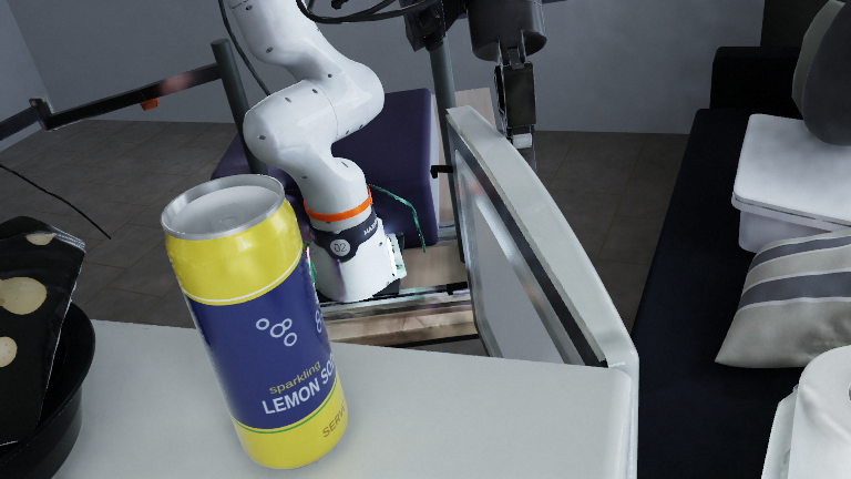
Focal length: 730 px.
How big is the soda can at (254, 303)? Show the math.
Physical size: about 15.0 cm
Endpoints: (213, 179), (308, 465)
Apparent size = sqrt((308 - 213)^2 + (465 - 179)^2) = 301 px
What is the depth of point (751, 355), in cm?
140.2
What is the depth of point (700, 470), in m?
1.291
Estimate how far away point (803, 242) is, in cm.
152.6
